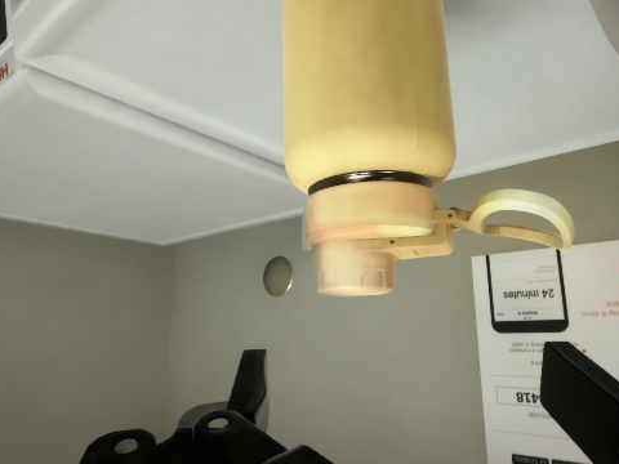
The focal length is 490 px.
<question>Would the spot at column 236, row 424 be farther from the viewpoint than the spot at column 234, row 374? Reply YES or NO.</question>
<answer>NO</answer>
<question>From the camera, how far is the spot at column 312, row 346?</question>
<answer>1.17m</answer>
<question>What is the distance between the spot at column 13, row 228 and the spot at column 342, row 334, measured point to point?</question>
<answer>0.86m</answer>
